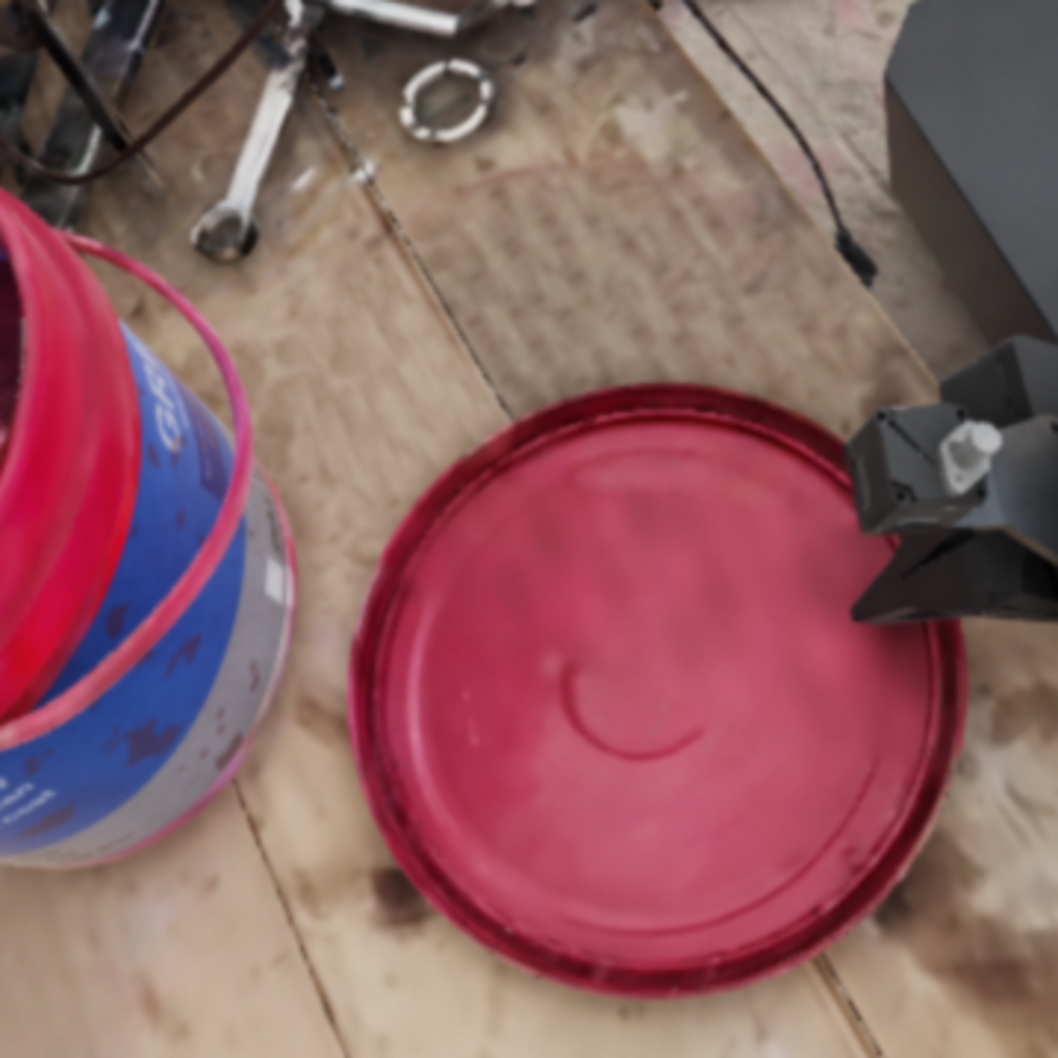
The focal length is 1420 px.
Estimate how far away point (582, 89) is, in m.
0.60
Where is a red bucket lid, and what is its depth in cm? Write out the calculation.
Pixel: (593, 750)
Opposite edges: (480, 442), (819, 951)
Apparent span = sqrt((819 - 480)^2 + (951 - 442)^2) = 612 px
True span: about 21.5 cm
Depth = focal length * true span / apparent span = 1420 * 21.5 / 612 = 49.9 cm
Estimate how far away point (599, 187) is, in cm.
57.7
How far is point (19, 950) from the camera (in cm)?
50.3
